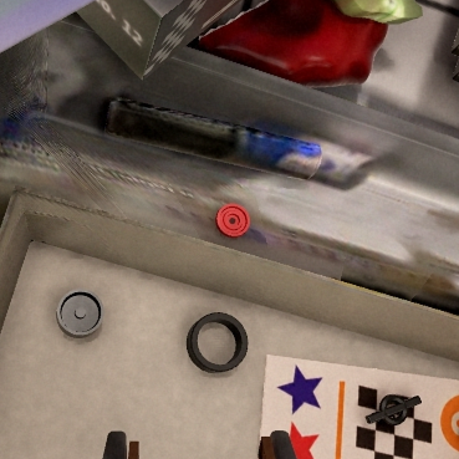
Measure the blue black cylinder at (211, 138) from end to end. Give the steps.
True size: about 8.1 cm
Edges: (107, 114), (320, 164)
Size in pixels = sqrt((320 - 107)^2 + (164 - 114)^2) = 219 px
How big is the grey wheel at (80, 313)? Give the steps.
True size: about 1.7 cm
Edges: (80, 288), (80, 338)
Size in pixels = 338 - 288 = 50 px
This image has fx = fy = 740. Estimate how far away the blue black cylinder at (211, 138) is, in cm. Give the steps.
Depth = focal length * true size / size in pixels = 740 * 8.1 / 219 = 27.4 cm
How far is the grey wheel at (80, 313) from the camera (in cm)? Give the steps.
Depth = focal length * true size / size in pixels = 740 * 1.7 / 50 = 25.2 cm
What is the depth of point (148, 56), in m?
0.233
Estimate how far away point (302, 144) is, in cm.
27.5
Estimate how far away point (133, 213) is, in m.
0.277
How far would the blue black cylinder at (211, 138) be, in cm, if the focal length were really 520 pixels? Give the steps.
Depth = focal length * true size / size in pixels = 520 * 8.1 / 219 = 19.2 cm
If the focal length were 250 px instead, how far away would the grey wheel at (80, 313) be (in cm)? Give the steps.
Depth = focal length * true size / size in pixels = 250 * 1.7 / 50 = 8.5 cm
